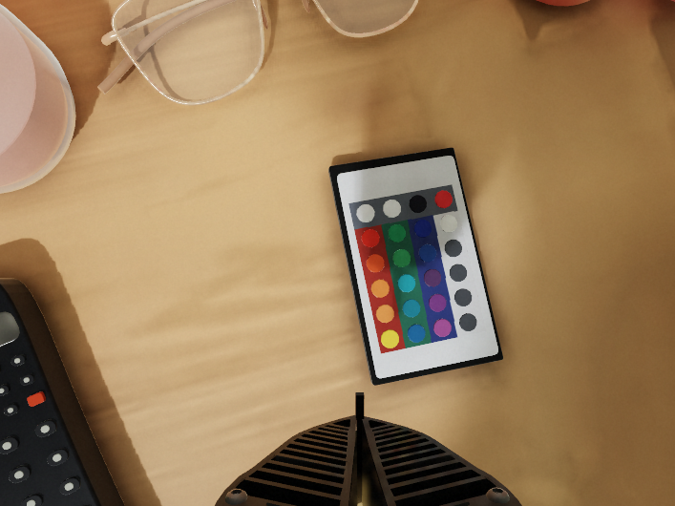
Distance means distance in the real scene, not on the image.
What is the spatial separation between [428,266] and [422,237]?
0.013m

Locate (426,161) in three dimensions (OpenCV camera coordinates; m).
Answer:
(0.038, -0.038, 0.197)

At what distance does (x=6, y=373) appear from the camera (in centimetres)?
16.8

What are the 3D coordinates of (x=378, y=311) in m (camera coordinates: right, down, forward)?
(0.017, 0.024, 0.191)

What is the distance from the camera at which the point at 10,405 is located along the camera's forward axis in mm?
167

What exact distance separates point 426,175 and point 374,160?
23 mm

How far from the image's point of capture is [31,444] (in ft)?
0.551

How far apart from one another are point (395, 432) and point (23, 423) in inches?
5.45

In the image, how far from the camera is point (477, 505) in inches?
3.16

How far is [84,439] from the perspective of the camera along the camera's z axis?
0.584 feet

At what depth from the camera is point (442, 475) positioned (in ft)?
0.299

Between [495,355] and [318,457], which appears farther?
[495,355]

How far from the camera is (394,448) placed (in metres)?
0.105

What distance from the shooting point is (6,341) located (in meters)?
0.169

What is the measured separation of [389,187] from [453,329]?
65 mm

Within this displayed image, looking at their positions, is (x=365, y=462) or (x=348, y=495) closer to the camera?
(x=348, y=495)

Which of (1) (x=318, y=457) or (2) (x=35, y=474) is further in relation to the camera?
(2) (x=35, y=474)
